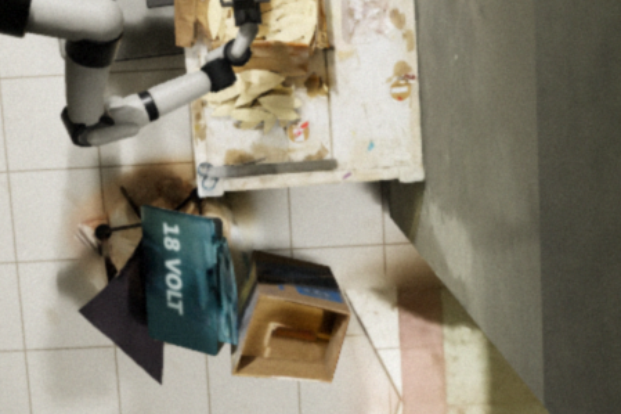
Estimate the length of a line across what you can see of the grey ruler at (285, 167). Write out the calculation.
Physical size ≈ 32.3 cm
Endpoints: (206, 172), (337, 164)
Size in pixels = √((337 - 206)² + (172 - 164)²) = 131 px
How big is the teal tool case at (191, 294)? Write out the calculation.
Physical size ≈ 39.7 cm
Endpoints: (186, 213), (195, 350)
Size in pixels = √((195 - 186)² + (350 - 213)²) = 137 px
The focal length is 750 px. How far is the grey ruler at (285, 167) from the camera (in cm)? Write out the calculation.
Distance from the camera = focal length × physical size / size in pixels = 750 × 32.3 / 131 = 184.9 cm
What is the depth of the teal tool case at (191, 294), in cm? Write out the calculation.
Distance from the camera = focal length × physical size / size in pixels = 750 × 39.7 / 137 = 217.3 cm
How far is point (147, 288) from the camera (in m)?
2.16
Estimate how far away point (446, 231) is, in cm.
167.3
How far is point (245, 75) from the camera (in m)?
1.79
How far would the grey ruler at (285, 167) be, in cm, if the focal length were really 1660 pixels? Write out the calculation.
Distance from the camera = focal length × physical size / size in pixels = 1660 × 32.3 / 131 = 409.3 cm
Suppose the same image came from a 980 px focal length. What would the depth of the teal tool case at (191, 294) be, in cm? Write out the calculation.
Distance from the camera = focal length × physical size / size in pixels = 980 × 39.7 / 137 = 284.0 cm
